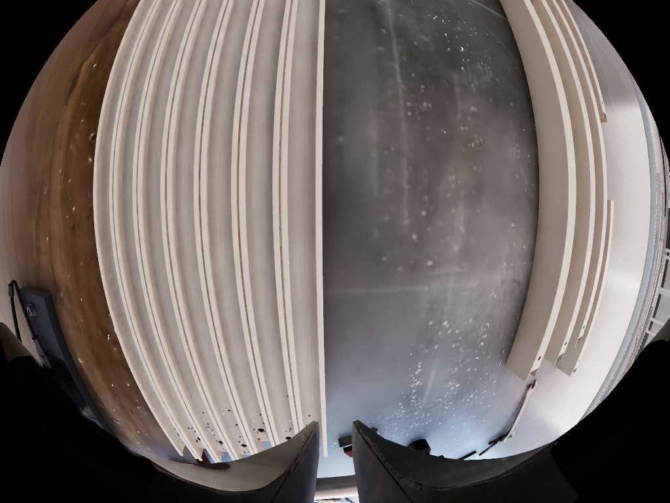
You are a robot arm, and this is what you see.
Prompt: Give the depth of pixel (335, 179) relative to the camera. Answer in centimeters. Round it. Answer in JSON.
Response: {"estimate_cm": 14}

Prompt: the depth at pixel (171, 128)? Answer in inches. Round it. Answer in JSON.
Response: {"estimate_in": 3}

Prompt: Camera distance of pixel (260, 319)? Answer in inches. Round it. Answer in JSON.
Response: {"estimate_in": 5}

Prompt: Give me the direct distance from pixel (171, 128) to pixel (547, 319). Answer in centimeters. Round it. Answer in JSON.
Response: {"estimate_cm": 32}

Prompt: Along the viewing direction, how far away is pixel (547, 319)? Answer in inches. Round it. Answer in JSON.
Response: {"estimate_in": 6}

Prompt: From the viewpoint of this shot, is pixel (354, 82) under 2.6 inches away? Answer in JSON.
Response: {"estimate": false}

